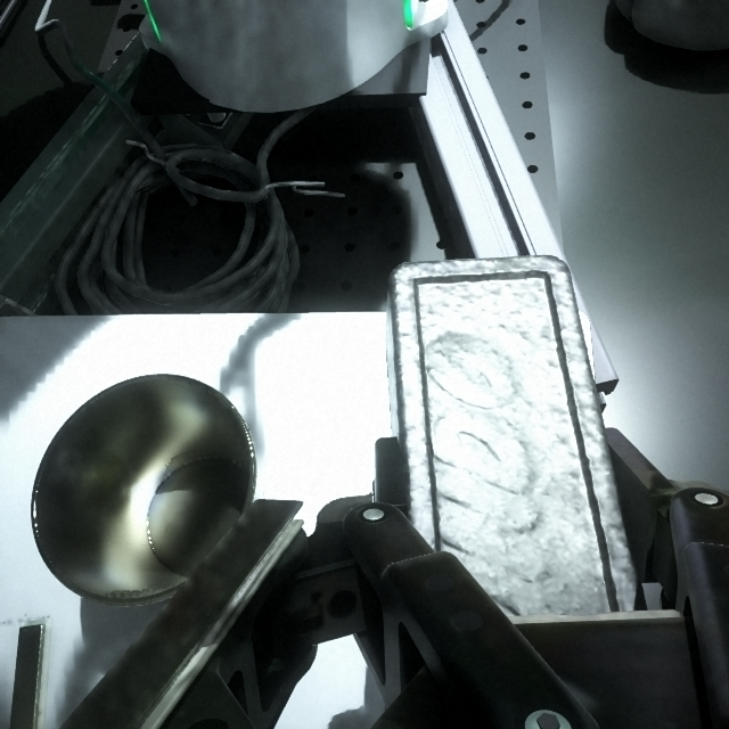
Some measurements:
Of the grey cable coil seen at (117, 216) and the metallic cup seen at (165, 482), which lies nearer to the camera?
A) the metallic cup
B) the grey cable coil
A
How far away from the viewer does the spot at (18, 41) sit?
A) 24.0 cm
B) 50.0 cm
B
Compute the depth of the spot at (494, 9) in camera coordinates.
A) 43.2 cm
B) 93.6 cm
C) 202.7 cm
A
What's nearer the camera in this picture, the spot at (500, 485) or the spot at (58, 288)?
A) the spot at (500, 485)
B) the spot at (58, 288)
A
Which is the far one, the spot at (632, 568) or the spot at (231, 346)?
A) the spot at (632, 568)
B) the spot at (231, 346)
B
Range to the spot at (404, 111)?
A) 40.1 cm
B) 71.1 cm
A
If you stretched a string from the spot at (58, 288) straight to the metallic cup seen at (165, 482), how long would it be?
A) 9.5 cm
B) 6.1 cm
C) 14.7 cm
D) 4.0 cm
C
